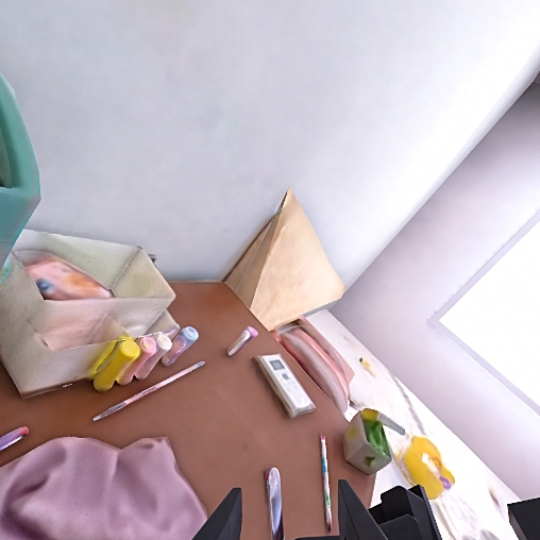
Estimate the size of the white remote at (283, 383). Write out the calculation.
Physical size ~ 12.9 cm
Endpoints: (265, 355), (302, 413)
Apparent size = sqrt((302 - 265)**2 + (413 - 355)**2) = 69 px
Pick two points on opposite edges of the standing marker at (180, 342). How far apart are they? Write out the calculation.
Physical size ~ 7.0 cm
Endpoints: (161, 362), (195, 328)
Apparent size = sqrt((195 - 161)**2 + (362 - 328)**2) = 48 px
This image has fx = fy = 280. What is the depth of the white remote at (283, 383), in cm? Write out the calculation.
Distance from the camera = focal length * physical size / apparent size = 280 * 12.9 / 69 = 52.3 cm
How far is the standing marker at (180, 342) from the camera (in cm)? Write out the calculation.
Distance from the camera = focal length * physical size / apparent size = 280 * 7.0 / 48 = 40.8 cm
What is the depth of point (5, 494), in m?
0.20
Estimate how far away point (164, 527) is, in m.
0.25
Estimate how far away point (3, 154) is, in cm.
15.5
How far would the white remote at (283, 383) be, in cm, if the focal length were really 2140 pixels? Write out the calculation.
Distance from the camera = focal length * physical size / apparent size = 2140 * 12.9 / 69 = 400.1 cm
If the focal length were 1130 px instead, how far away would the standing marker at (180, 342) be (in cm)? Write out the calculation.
Distance from the camera = focal length * physical size / apparent size = 1130 * 7.0 / 48 = 164.8 cm
